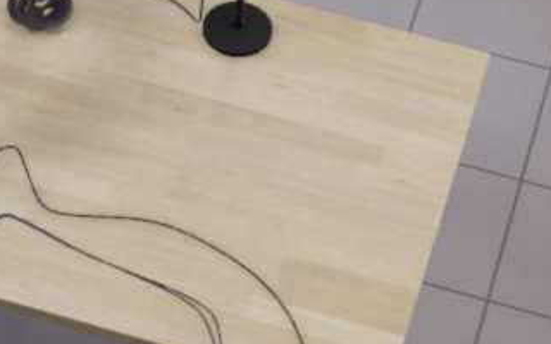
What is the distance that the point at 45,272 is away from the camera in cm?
337.7

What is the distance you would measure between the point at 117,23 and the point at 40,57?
15.3 cm

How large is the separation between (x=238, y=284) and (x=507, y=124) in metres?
1.365

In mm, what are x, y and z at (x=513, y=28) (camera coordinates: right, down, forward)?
(523, -315, 4779)

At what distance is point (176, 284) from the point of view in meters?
3.382

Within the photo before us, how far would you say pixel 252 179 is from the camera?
3.520 meters

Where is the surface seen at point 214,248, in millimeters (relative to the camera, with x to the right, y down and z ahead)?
(-97, 121, 3427)

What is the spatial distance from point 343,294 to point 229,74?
47.8 cm

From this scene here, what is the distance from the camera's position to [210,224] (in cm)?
345.9

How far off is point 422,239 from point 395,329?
0.182 m

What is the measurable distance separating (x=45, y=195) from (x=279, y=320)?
1.438 ft

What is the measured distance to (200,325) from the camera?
333.8cm

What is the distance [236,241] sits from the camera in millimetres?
3442

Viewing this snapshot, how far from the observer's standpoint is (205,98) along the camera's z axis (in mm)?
3617

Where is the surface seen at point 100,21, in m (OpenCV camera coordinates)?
(-0.299, -0.258, 3.705)

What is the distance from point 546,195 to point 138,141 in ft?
4.060

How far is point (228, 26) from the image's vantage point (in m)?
3.698

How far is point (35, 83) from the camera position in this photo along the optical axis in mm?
3610
